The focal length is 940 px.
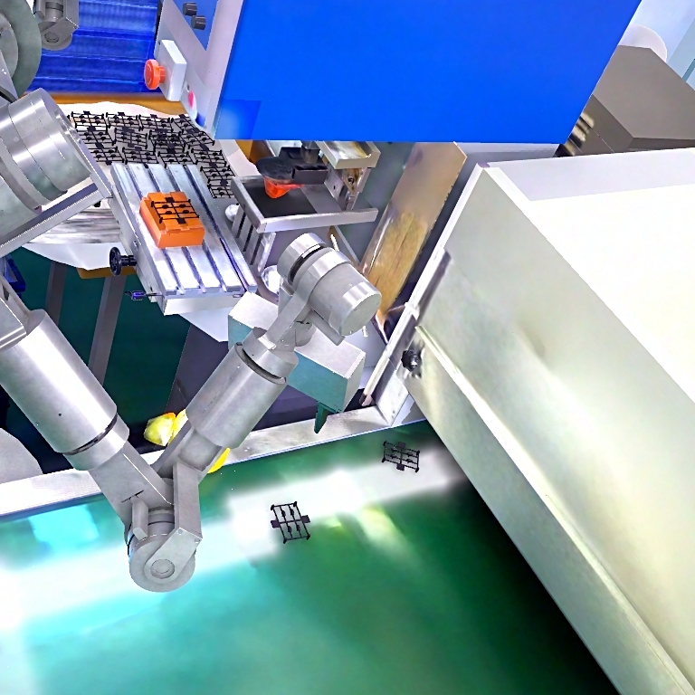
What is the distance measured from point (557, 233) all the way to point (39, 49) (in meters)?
0.699

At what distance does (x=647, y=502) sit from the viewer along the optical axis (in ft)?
3.946

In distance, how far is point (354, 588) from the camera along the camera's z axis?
138.3 centimetres

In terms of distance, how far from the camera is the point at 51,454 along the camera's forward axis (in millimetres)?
2260

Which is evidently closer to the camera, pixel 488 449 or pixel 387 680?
pixel 387 680

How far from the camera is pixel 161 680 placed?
1192mm

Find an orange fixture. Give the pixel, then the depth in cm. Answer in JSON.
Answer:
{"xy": [195, 228], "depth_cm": 143.4}

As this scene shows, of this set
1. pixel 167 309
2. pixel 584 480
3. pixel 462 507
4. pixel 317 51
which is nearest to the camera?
pixel 317 51

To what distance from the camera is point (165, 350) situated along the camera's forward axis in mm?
2615

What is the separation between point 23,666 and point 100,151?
3.304 ft

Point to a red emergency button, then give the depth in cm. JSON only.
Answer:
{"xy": [154, 72], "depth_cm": 124.2}

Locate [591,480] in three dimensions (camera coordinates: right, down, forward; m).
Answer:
(0.329, 0.179, 1.275)

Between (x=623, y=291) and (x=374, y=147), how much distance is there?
0.417m

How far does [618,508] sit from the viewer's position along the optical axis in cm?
124.4

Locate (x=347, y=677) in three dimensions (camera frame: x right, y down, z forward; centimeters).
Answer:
(-0.1, 44.7, 127.9)

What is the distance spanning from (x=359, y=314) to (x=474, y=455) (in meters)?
0.573

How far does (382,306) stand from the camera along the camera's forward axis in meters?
1.625

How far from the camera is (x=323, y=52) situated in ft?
3.953

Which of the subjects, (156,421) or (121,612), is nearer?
(121,612)
